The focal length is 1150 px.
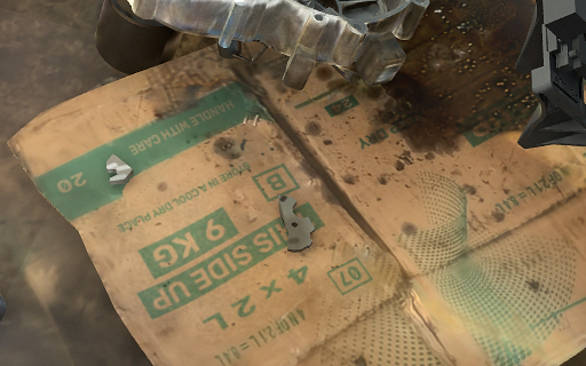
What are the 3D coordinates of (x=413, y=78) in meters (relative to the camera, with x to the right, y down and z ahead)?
(0.132, -0.114, 1.252)

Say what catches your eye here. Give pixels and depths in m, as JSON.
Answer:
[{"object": "small grey metal bracket", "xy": [300, 244], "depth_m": 1.118}]

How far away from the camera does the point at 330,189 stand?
1.168 metres

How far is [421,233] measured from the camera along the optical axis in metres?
1.140

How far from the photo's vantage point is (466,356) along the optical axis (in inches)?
42.30

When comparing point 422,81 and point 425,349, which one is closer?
point 425,349

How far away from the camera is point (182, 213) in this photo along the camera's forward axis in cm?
113.9

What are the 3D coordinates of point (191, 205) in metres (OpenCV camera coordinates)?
(-0.101, 0.022, 1.144)

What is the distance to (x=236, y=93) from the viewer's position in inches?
48.35

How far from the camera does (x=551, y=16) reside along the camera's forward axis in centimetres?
81.0

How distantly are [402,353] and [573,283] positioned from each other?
189mm

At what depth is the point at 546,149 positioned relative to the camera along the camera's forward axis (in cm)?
119.8

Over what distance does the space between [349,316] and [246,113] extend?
10.18 inches

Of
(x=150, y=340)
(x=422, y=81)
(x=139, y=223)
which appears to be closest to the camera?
(x=150, y=340)

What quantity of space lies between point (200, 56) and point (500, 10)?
1.124 ft

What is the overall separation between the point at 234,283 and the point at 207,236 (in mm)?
58

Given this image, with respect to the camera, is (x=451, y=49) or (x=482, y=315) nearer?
(x=482, y=315)

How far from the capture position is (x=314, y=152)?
1192mm
